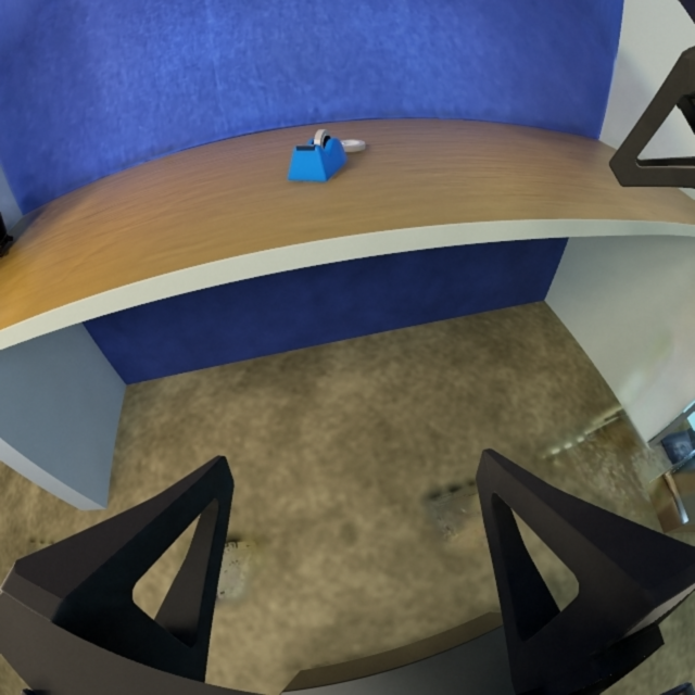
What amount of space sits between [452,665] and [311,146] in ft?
2.88

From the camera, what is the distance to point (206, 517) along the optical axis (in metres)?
0.09

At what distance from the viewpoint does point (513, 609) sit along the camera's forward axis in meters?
0.07

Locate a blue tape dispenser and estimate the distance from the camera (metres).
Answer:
(311, 164), 0.409 metres

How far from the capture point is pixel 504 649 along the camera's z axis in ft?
1.37

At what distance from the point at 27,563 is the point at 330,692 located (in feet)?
2.24

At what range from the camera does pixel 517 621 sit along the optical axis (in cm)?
6.5

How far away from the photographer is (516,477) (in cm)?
7.8

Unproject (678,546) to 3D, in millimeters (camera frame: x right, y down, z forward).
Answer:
(61, 37, 34)

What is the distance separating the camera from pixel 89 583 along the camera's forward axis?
37 mm

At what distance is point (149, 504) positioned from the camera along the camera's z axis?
0.07 metres

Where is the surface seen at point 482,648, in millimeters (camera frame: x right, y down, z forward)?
(253, 563, 428)

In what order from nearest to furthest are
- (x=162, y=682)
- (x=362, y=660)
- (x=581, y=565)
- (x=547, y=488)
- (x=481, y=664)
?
(x=162, y=682) → (x=581, y=565) → (x=547, y=488) → (x=481, y=664) → (x=362, y=660)

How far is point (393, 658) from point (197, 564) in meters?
0.72

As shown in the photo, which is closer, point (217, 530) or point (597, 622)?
point (597, 622)

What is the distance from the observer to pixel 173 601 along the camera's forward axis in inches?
2.82

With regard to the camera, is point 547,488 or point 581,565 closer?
point 581,565

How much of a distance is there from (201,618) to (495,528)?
0.09 m
